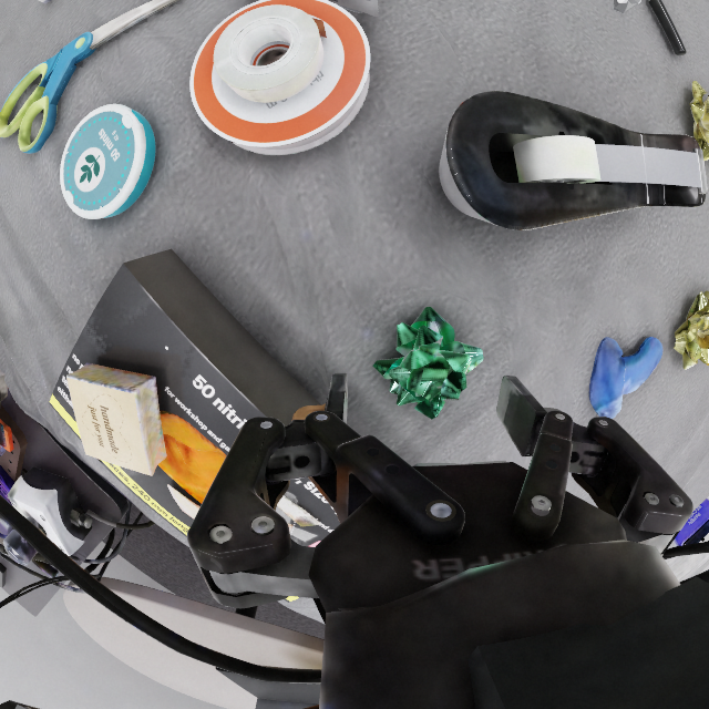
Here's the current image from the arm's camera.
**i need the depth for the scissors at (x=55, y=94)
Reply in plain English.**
It's about 142 mm away.

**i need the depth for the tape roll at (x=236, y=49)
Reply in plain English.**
It's about 117 mm away.

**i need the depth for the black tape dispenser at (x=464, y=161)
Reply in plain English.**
It's about 117 mm away.

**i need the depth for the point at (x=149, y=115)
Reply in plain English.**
It's about 163 mm away.

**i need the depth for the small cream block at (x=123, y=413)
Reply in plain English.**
It's about 144 mm away.

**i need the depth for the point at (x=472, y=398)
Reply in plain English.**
It's about 226 mm away.

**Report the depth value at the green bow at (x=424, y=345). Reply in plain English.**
Close to 188 mm.

